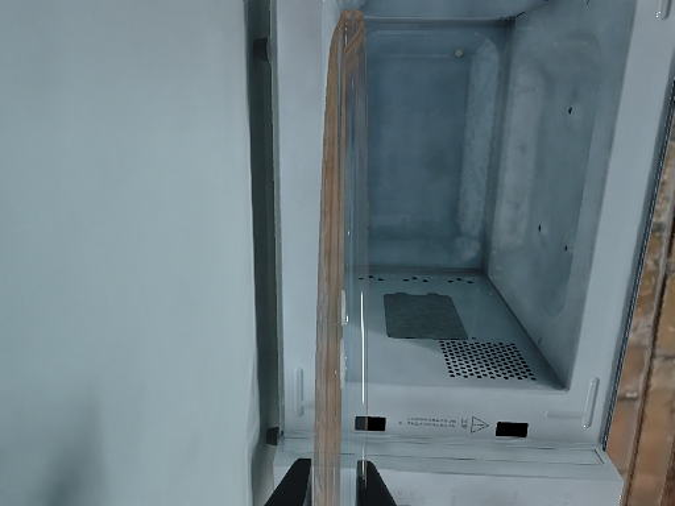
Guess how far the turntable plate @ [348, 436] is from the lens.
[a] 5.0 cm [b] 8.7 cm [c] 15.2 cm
[b]
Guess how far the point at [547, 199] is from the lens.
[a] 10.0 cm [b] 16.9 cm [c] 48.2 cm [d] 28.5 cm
[c]
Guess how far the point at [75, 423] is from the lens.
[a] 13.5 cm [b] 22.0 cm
[a]
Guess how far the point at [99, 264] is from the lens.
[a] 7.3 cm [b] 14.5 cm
[b]
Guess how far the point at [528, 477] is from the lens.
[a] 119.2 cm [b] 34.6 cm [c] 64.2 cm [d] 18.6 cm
[b]
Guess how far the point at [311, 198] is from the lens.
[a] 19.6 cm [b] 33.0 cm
[b]
